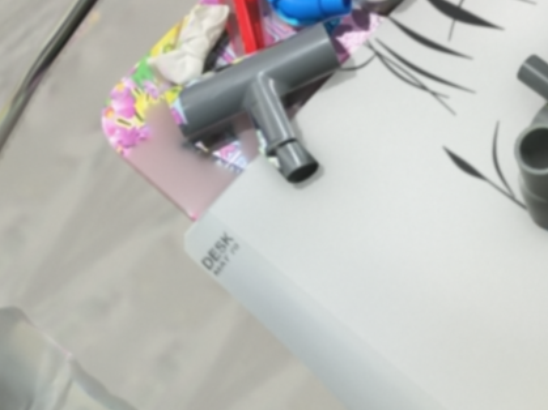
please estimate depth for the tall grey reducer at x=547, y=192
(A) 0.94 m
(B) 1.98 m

B

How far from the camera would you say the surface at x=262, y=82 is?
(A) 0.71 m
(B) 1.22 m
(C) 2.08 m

C

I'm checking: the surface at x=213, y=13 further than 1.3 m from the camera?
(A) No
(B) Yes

B

